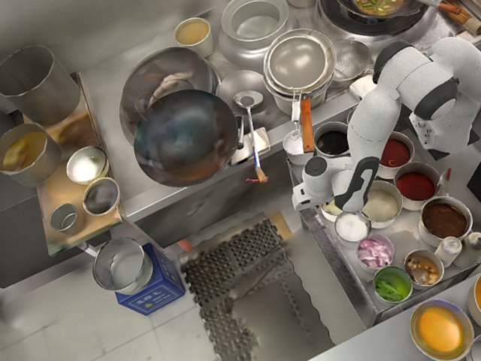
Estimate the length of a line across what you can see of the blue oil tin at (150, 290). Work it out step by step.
True size ≈ 32.9 cm
Edge pixels: (137, 312), (169, 259)
Size in the image = √((169 - 137)² + (312 - 259)²) = 62 px
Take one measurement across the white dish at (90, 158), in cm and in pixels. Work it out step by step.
True size ≈ 18.7 cm
Edge pixels: (67, 175), (106, 155)
Size in the image = √((106 - 67)² + (175 - 155)²) = 44 px
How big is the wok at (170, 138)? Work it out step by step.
True size ≈ 42.9 cm
Edge pixels: (133, 138), (237, 138)
Size in the image = 237 - 133 = 104 px
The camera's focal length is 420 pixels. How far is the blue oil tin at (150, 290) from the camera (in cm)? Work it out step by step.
Depth = focal length · true size / size in the image = 420 · 32.9 / 62 = 222.9 cm
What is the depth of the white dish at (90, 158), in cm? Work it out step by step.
Depth = focal length · true size / size in the image = 420 · 18.7 / 44 = 178.5 cm
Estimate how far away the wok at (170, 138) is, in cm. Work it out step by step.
Depth = focal length · true size / size in the image = 420 · 42.9 / 104 = 173.2 cm
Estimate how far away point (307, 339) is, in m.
2.134
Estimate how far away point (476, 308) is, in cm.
121.6
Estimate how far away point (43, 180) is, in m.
1.938
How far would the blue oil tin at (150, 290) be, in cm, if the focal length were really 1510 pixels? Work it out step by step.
Depth = focal length · true size / size in the image = 1510 · 32.9 / 62 = 801.3 cm
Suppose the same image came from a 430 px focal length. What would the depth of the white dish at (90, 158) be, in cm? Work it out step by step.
Depth = focal length · true size / size in the image = 430 · 18.7 / 44 = 182.8 cm
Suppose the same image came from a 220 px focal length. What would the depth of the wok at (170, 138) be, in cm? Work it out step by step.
Depth = focal length · true size / size in the image = 220 · 42.9 / 104 = 90.8 cm
